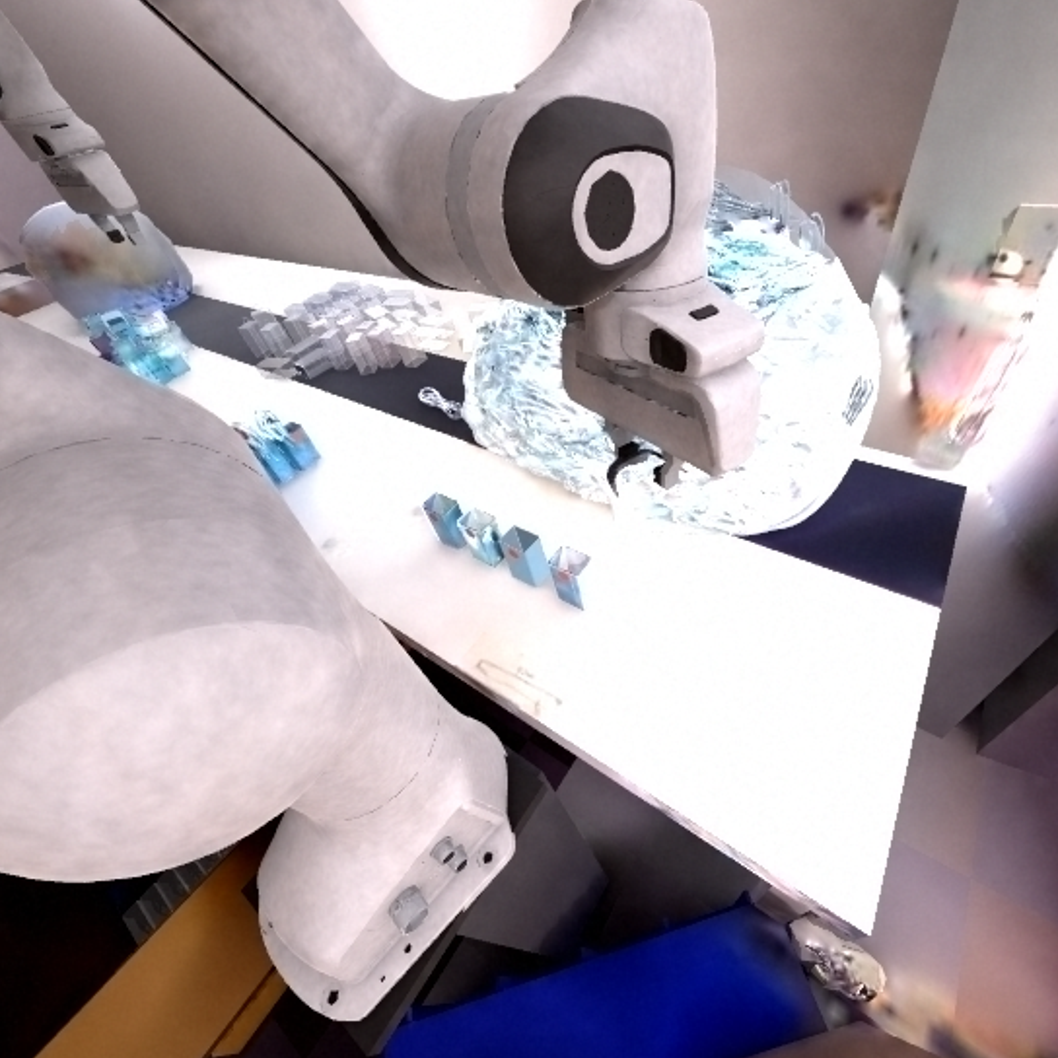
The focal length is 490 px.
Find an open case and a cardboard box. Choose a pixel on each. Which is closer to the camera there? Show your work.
Open case: pixel (566, 578), depth ~ 54.2 cm
Cardboard box: pixel (232, 1039), depth ~ 82.3 cm
Compare the depths: 54.2 < 82.3
Answer: open case
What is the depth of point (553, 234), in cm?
22.8
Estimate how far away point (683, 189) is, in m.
0.28
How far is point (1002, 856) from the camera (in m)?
0.89
